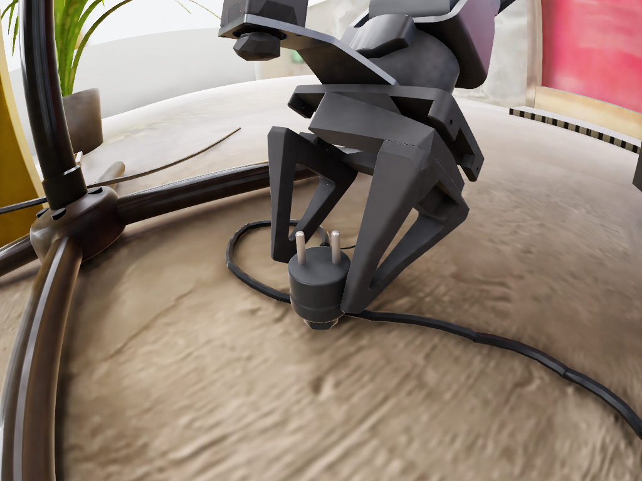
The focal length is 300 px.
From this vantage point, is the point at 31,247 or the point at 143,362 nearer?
the point at 143,362

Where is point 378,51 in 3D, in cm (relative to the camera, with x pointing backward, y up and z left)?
(-12.6, 9.3, -2.8)

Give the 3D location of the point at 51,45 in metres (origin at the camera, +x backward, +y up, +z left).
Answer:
(-0.147, 0.171, 0.236)

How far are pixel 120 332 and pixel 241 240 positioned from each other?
0.396 ft

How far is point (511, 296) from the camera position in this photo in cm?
15.8

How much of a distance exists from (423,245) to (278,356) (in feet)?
0.29

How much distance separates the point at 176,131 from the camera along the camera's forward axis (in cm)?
88.6

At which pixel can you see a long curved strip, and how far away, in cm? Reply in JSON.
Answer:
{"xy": [610, 138], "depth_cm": 57.8}

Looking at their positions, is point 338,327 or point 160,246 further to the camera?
point 160,246

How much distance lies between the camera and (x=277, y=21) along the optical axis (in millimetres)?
84

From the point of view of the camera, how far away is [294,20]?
8.8cm

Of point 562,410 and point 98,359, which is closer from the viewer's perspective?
point 562,410

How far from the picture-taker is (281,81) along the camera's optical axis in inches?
63.80

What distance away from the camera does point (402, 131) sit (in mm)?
108

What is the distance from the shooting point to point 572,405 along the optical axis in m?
0.09

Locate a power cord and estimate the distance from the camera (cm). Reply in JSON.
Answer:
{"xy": [582, 380], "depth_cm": 9.4}

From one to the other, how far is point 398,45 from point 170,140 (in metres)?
0.82

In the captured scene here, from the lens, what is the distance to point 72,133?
2.544 ft

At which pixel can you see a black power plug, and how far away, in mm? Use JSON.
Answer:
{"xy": [320, 288], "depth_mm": 130}

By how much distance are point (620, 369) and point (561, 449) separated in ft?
0.22
